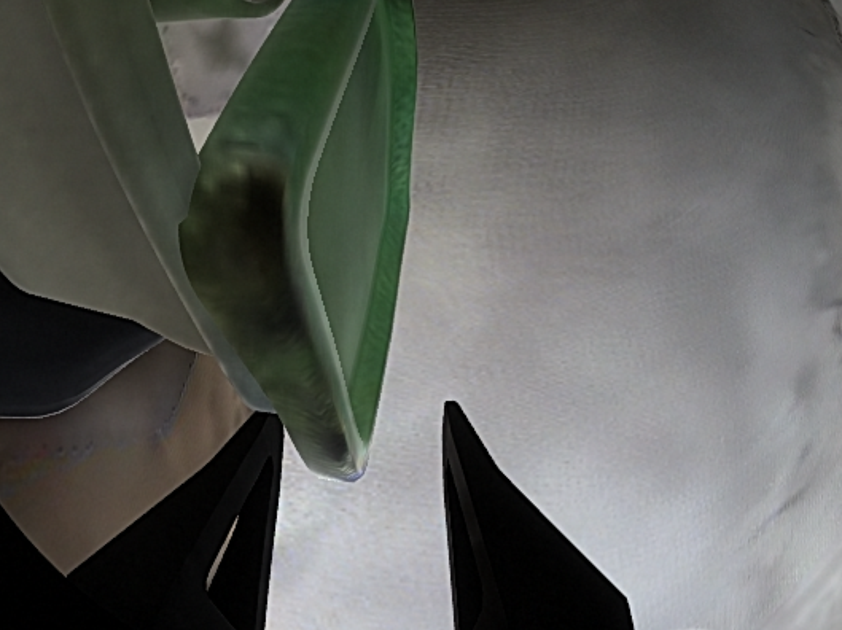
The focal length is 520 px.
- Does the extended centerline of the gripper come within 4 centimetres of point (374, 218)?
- Yep
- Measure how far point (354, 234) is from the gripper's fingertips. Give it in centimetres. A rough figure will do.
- 5 centimetres
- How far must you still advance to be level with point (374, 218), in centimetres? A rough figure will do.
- 6 centimetres
